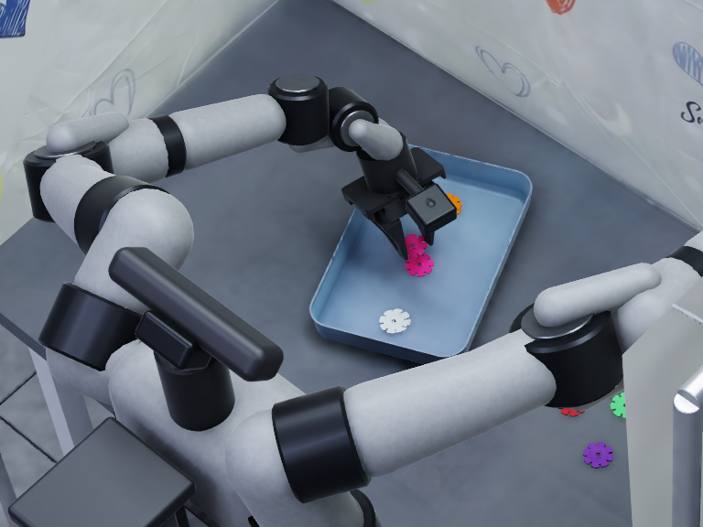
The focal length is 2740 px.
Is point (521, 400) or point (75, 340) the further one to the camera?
point (75, 340)

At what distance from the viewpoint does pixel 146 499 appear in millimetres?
2357

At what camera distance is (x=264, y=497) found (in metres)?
2.269

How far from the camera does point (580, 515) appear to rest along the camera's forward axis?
2.874 m

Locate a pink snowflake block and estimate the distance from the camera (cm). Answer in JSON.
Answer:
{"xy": [415, 263], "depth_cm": 307.9}

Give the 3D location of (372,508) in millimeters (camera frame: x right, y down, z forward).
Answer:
(18, 213, 2378)

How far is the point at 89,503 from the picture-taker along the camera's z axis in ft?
7.742

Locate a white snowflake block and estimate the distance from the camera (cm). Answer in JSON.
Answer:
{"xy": [392, 317], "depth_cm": 303.6}

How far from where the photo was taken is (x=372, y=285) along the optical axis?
3.070 metres

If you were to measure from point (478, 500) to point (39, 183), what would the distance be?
580 mm

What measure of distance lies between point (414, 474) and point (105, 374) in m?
0.542

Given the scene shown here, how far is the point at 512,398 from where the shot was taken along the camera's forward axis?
7.426 ft

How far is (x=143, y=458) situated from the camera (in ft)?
7.814

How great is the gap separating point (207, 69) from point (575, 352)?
1128mm

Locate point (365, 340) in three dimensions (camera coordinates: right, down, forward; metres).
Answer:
(0.016, 0.085, 2.993)

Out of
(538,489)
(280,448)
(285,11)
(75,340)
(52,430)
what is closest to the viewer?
(280,448)

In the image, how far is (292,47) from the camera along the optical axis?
3290 millimetres

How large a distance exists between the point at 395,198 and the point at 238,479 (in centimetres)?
76.1

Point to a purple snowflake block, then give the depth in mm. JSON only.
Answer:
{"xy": [601, 458], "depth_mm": 2910}
